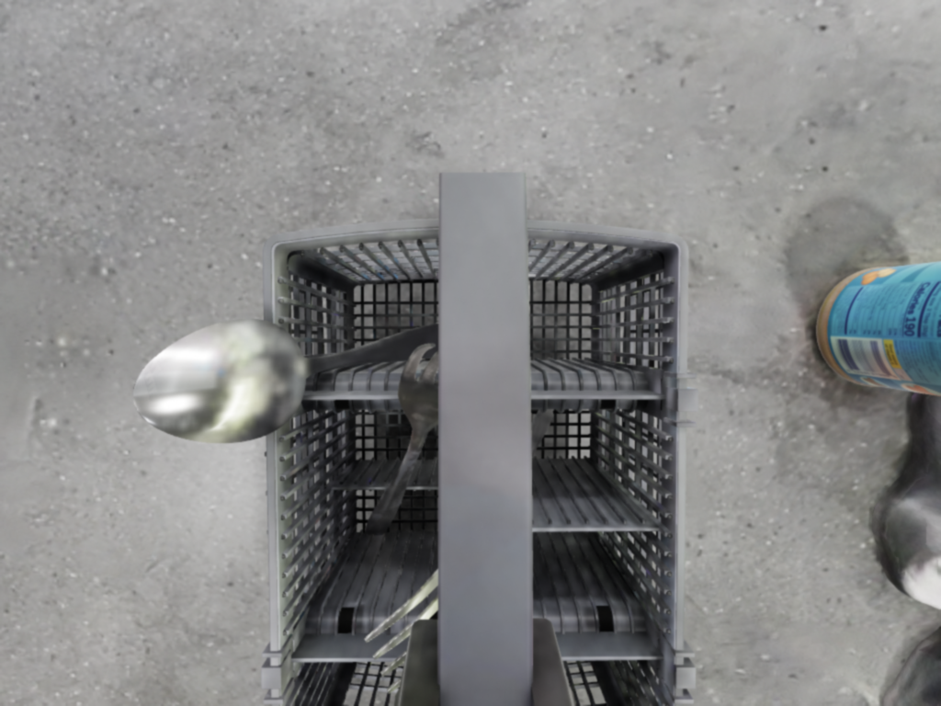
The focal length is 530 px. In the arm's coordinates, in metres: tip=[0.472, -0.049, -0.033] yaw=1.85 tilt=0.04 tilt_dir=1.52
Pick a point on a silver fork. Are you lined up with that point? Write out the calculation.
Silver fork: at (415, 406)
Going straight down, the gripper lands at: (471, 551)
Offset right in the image: about -0.019 m
Offset up in the image: about 0.042 m
Image right, in the arm's axes = (cos(yaw), sin(yaw)) = (cos(1.85), sin(1.85)) = (-0.276, 0.961)
Image up, in the arm's axes = (-sin(yaw), cos(yaw)) = (-0.961, -0.276)
Move = offset right * image right + offset up * image up = -0.019 * (-0.276, 0.961) + 0.042 * (-0.961, -0.276) = (-0.035, -0.030) m
New position = tip + move = (0.472, -0.049) + (-0.035, -0.030) = (0.437, -0.079) m
Length of the move = sqrt((-0.035)^2 + (-0.030)^2) = 0.046 m
Lined up (within 0.02 m)? 0.046 >= 0.02, so no
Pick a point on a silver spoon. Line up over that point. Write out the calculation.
Silver spoon: at (202, 385)
Going straight down, the gripper lands at: (471, 551)
Offset right in the image: about -0.080 m
Offset up in the image: about 0.055 m
Image right, in the arm's axes = (cos(yaw), sin(yaw)) = (cos(1.85), sin(1.85)) = (-0.276, 0.961)
Image up, in the arm's axes = (-sin(yaw), cos(yaw)) = (-0.961, -0.276)
Move = offset right * image right + offset up * image up = -0.080 * (-0.276, 0.961) + 0.055 * (-0.961, -0.276) = (-0.031, -0.092) m
New position = tip + move = (0.472, -0.049) + (-0.031, -0.092) = (0.441, -0.141) m
Length of the move = sqrt((-0.031)^2 + (-0.092)^2) = 0.097 m
Lined up before moving (within 0.02 m)? 0.097 >= 0.02, so no
